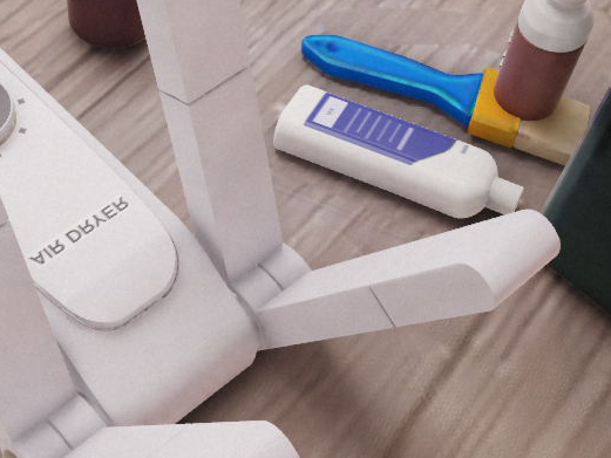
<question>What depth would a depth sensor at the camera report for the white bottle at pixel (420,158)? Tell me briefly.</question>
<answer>It's roughly 660mm from the lens.</answer>
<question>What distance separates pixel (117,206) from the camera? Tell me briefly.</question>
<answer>560mm from the camera.</answer>
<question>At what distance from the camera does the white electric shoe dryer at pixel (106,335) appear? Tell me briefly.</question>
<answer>Roughly 533mm from the viewpoint.</answer>
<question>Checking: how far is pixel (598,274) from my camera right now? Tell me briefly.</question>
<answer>It's roughly 621mm from the lens.</answer>
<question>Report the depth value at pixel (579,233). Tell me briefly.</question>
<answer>I'd say 614mm.</answer>
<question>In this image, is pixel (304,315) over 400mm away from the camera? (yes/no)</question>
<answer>yes</answer>
